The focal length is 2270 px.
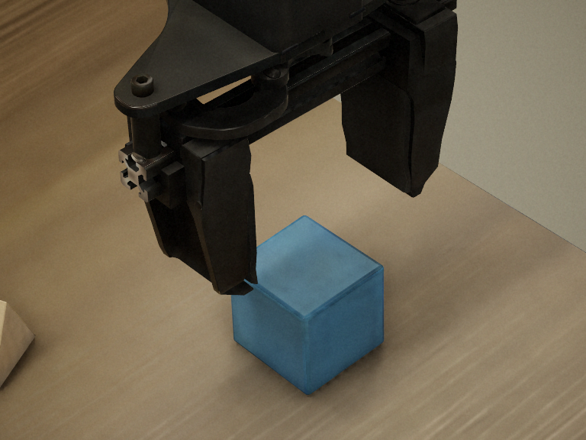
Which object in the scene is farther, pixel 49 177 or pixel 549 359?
pixel 49 177

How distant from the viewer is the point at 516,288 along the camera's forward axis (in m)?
0.637

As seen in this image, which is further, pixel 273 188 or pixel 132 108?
pixel 273 188

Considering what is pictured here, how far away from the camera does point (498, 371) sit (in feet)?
2.011

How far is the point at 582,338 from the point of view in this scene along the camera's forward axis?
0.622 metres

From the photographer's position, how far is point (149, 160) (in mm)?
525

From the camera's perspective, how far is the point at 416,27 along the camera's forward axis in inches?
21.97

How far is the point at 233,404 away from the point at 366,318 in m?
0.042

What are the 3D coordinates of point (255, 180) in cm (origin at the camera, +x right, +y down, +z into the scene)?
(-1.1, -1.2, 67.4)

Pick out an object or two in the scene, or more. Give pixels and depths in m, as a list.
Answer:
- blue cube [308,308]: 0.592 m

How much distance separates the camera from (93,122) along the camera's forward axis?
697mm

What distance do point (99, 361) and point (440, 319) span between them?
0.095 meters

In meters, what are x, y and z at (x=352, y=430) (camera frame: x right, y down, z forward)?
(0.016, 0.055, 0.598)

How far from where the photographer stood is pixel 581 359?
2.020ft

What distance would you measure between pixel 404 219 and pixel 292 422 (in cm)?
8.6

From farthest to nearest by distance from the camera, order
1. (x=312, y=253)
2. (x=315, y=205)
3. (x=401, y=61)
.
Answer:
1. (x=315, y=205)
2. (x=312, y=253)
3. (x=401, y=61)

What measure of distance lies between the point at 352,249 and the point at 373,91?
0.175 feet

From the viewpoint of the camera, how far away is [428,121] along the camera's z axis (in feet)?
1.884
